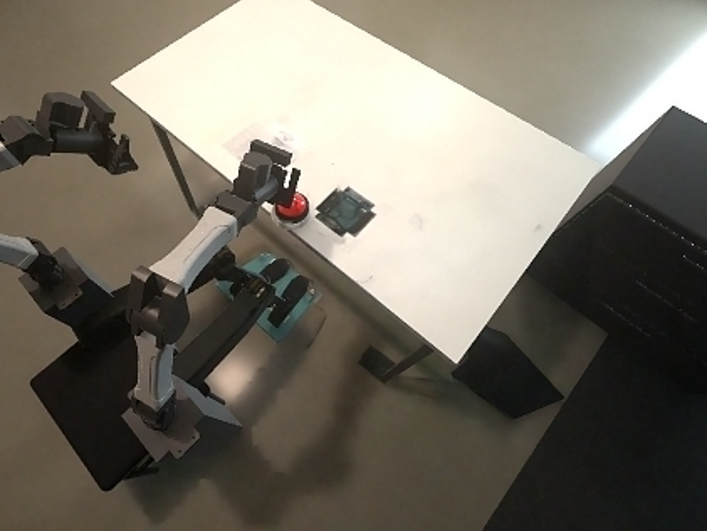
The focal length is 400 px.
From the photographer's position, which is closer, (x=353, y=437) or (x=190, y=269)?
(x=190, y=269)

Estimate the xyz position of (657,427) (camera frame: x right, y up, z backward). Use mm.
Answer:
(1195, -647, -1818)

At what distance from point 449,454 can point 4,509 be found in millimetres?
1706

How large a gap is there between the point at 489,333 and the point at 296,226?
112.2 cm

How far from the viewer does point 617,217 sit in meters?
1.486

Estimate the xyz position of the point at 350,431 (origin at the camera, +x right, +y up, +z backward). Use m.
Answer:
(-0.029, -0.665, -1.637)

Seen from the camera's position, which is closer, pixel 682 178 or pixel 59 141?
pixel 59 141

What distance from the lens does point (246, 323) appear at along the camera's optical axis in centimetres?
121.7

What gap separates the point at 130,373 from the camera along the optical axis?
118.2cm

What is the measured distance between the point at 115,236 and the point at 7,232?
0.549m

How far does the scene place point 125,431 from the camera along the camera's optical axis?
3.667 feet

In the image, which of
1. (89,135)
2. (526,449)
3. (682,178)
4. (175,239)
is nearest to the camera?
(89,135)

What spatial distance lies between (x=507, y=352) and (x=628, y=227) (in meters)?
0.666

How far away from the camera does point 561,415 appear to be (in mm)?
1781

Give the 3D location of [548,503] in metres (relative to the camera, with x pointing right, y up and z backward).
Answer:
(0.705, -0.885, -1.640)

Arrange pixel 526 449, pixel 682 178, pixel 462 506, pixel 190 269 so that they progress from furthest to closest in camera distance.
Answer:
pixel 526 449
pixel 462 506
pixel 682 178
pixel 190 269

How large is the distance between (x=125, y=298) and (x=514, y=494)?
5.206 feet

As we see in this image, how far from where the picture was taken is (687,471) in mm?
1765

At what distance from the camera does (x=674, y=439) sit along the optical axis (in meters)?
1.808

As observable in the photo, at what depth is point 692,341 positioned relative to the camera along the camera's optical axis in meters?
1.660

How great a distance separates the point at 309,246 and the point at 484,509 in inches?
48.44

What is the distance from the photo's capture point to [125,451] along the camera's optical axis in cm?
109.8

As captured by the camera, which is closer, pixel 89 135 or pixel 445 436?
pixel 89 135
